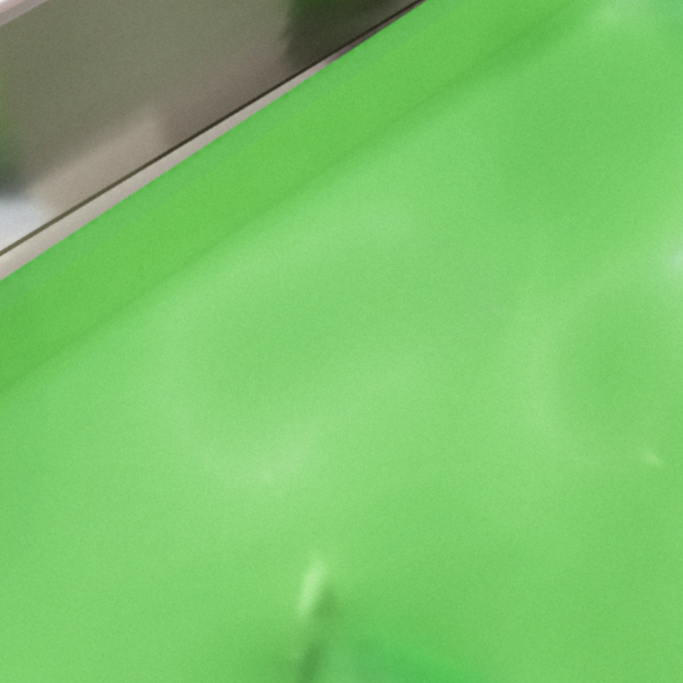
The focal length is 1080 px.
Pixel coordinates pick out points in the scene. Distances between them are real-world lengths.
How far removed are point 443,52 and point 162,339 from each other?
10.8 centimetres

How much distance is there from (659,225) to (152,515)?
0.15 metres

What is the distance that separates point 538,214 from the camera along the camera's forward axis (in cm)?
28.7

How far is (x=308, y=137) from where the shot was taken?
281mm

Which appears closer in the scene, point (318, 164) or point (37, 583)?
point (37, 583)

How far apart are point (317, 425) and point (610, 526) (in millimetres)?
75

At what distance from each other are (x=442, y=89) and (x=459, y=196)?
0.03 meters

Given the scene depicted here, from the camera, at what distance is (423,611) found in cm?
25.4

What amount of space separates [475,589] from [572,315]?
7.4 cm

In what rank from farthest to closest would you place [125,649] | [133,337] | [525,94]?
[525,94]
[133,337]
[125,649]

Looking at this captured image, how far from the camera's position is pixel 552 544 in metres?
0.26

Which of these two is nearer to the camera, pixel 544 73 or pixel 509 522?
pixel 509 522

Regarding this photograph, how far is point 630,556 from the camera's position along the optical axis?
260 mm

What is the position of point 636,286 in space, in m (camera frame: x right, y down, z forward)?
(0.077, -0.014, 0.282)

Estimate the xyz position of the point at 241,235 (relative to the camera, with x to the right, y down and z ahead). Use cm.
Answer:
(-2.6, -2.8, 28.0)

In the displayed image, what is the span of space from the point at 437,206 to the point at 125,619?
131 mm

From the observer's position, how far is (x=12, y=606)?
0.820 feet

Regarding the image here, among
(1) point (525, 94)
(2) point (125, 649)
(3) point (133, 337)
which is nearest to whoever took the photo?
(2) point (125, 649)

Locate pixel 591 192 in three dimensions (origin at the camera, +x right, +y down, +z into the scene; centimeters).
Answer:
(6.7, -4.0, 28.9)

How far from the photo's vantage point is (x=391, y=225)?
28.4 cm

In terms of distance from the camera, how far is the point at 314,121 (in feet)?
0.92

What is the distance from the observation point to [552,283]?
0.922ft

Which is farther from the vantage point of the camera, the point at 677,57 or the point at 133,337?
the point at 677,57
